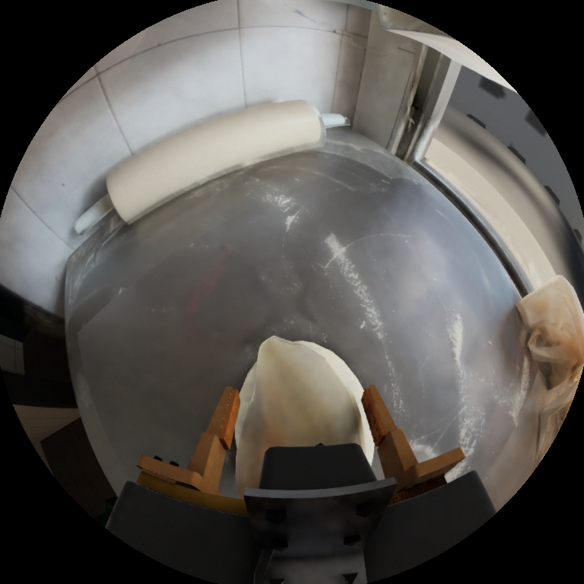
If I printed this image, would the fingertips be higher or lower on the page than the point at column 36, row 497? Higher
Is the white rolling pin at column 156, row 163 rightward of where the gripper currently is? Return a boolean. False
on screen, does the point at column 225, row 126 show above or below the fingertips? Above
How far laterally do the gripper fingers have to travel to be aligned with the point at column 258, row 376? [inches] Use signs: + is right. -1
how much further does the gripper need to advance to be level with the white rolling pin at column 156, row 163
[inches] 6
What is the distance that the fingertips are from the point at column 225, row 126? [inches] 12
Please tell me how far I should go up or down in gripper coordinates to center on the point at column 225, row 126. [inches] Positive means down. -9
